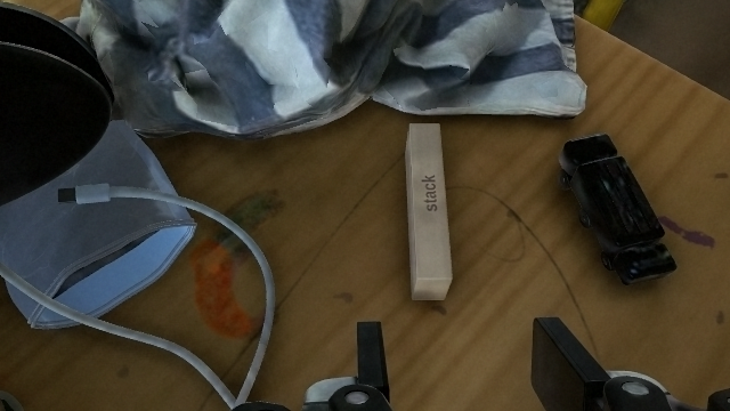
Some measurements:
[INFO] depth of the white charging cable @ x=80, y=192 (inches): 8.9
[INFO] camera-to-spot at pixel x=21, y=161 distance (inches): 8.6
[INFO] depth at the black toy vehicle @ x=594, y=182 (inches): 9.8
[INFO] the spot at pixel x=356, y=97 z distance from camera (inches): 10.7
